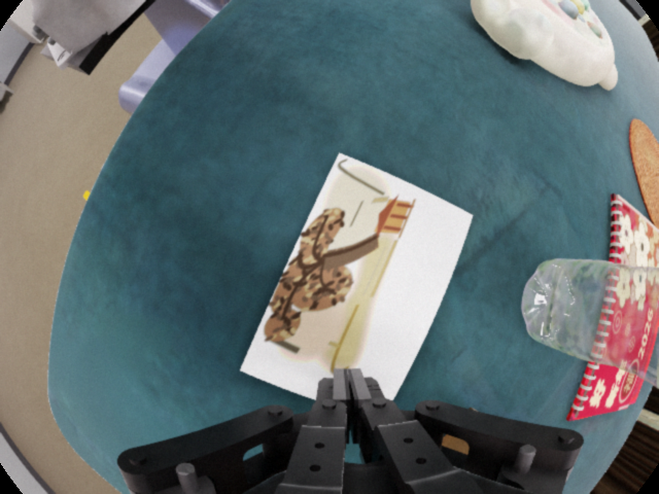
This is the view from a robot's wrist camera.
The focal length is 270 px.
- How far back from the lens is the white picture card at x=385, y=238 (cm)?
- 15.4 cm.
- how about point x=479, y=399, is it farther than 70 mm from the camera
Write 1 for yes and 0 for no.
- 1
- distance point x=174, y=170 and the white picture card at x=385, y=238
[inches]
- 5.7 in.
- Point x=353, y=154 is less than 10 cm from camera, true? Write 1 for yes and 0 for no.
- 0
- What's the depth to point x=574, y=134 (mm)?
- 160 mm.
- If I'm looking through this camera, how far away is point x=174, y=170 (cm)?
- 15.9 cm.
